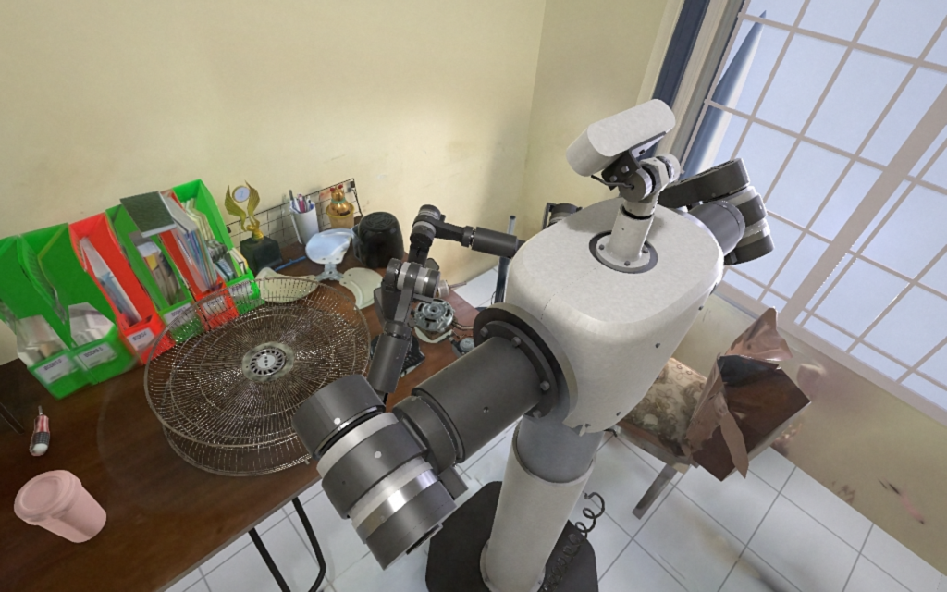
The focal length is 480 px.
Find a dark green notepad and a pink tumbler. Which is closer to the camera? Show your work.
Dark green notepad: at (153, 208), depth ≈ 117.5 cm
Pink tumbler: at (36, 501), depth ≈ 82.1 cm
Depths: 82.1 < 117.5
Closer: pink tumbler
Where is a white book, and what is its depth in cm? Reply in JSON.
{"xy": [110, 288], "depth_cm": 108.2}
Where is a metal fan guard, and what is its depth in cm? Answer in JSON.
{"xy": [252, 376], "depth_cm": 111.9}
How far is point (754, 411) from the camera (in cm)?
120.1
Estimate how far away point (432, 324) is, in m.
1.251
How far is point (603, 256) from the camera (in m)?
0.628
